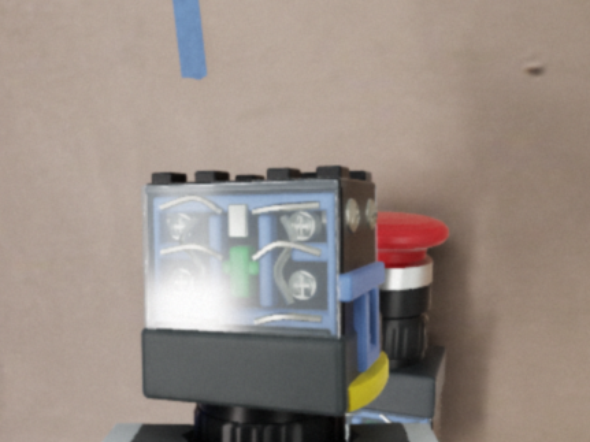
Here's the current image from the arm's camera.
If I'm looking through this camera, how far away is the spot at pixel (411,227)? 17.3 centimetres
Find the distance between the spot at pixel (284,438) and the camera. 10.3 centimetres
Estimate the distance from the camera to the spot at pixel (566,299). 19.0 centimetres
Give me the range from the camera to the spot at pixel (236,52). 21.9 centimetres
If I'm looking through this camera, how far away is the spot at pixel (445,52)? 19.6 centimetres
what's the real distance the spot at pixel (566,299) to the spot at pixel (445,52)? 8.3 centimetres
